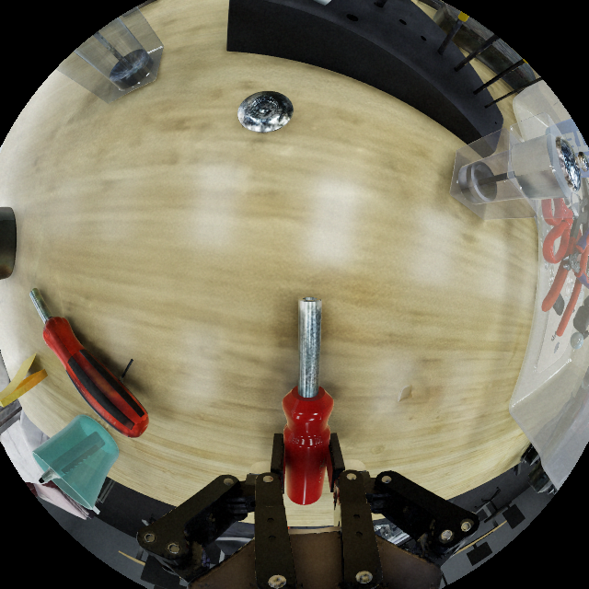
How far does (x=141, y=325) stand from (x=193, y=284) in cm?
4.9

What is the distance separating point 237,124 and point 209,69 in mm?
58

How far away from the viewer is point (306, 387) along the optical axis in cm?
10.7

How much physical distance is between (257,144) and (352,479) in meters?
0.178

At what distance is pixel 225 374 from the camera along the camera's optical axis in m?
0.130

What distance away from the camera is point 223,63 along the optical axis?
8.7 cm

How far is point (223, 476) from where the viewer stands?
0.080m

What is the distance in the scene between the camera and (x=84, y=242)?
0.108 metres

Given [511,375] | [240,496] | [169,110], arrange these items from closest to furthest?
[240,496] < [169,110] < [511,375]

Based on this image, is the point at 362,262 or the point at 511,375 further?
the point at 511,375

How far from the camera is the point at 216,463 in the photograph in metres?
0.149

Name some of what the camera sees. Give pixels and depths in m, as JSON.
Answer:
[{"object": "shiny silver disc", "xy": [272, 113], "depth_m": 0.096}, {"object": "red screwdriver handle", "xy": [103, 392], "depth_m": 0.097}, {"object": "teal cup", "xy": [93, 444], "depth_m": 0.116}, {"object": "small clear container", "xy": [498, 177], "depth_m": 0.067}]

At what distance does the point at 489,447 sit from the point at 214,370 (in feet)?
1.153

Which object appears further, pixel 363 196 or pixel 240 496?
pixel 363 196

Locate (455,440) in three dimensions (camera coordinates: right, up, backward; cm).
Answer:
(16.6, -15.0, -15.8)

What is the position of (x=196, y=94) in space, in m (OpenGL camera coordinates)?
(-0.061, 0.124, -0.092)

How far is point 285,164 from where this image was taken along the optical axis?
10.6 centimetres

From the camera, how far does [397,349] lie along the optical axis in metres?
0.130
